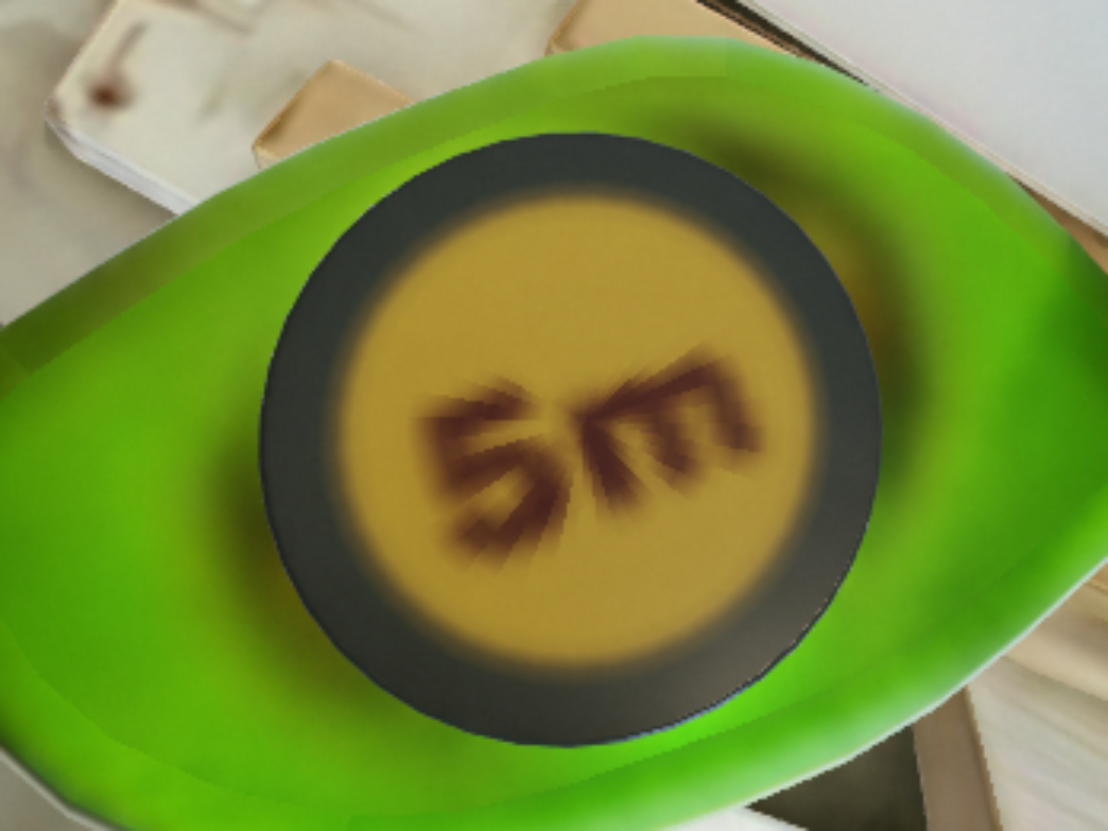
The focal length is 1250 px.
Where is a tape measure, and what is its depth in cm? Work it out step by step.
Position in the image: (507, 453)
Edges: (361, 124), (708, 817)
Apparent size = √((708 - 361)² + (817 - 124)²) = 775 px
Actual size ≈ 4.4 cm
Depth = focal length × actual size / apparent size = 1250 × 4.4 / 775 = 7.1 cm
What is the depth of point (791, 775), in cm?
7.1
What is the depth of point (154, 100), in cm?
19.8
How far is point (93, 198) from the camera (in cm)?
20.8
